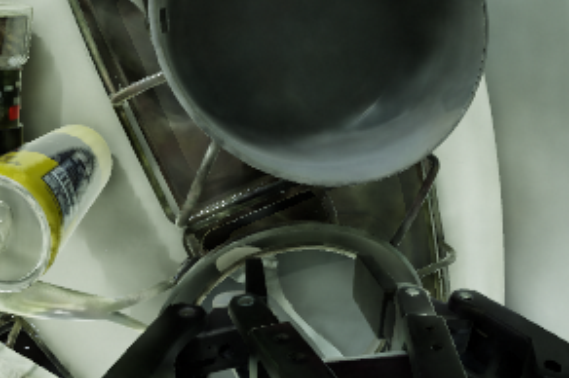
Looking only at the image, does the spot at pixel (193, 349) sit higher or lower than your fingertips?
lower

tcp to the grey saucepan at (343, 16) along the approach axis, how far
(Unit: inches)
3.7 inches

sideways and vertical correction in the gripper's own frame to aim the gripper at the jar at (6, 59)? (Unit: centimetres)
left: 17.8 centimetres / up: 11.8 centimetres

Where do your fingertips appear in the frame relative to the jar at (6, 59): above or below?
below

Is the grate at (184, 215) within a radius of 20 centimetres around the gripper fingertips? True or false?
true

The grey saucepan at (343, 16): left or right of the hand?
right

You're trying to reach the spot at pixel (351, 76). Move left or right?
right

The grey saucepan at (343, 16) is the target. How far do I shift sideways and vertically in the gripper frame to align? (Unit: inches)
right: 1.5 inches / up: 5.3 inches

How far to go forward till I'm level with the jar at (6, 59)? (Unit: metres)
0.077 metres

